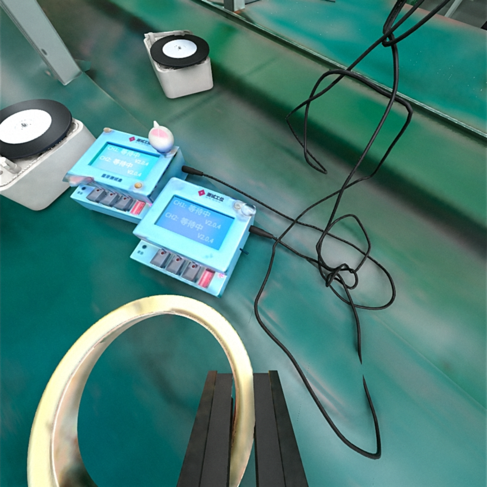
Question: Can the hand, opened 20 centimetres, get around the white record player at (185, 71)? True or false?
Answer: True.

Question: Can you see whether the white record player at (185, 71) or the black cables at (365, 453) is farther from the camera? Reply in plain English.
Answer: It's the white record player.

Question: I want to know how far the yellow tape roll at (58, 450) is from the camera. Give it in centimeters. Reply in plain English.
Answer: About 7.3 centimetres.

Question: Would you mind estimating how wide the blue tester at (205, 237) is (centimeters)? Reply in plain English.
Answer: 10.4 centimetres, roughly.

